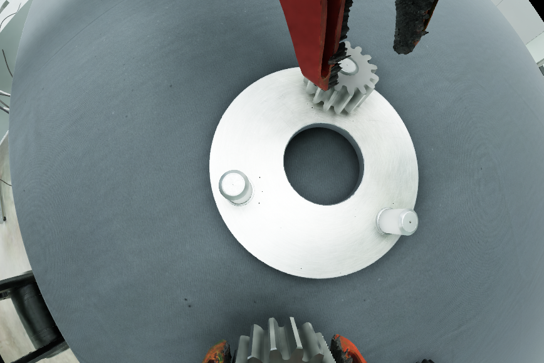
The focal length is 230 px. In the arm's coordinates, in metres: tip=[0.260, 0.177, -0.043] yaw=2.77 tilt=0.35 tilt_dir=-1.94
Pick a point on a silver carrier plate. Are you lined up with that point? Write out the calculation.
Silver carrier plate: pixel (272, 204)
Spot straight below the gripper: (276, 313)
Offset right in the picture: about -0.003 m
Offset up in the picture: about 0.069 m
Picture right, in the arm's axes = (cos(yaw), sin(yaw)) = (cos(2.77), sin(2.77)) = (-0.932, 0.363)
Picture up, in the arm's axes = (-sin(yaw), cos(yaw)) = (-0.363, -0.932)
Move = offset right * picture right + offset up * picture up = -0.003 * (-0.932, 0.363) + 0.069 * (-0.363, -0.932) = (-0.022, -0.065) m
Target = tip + move = (0.260, 0.177) + (-0.022, -0.065) = (0.238, 0.112) m
Length of the move = sqrt((-0.022)^2 + (-0.065)^2) = 0.069 m
Lined up (within 0.02 m)? 0.069 >= 0.02, so no
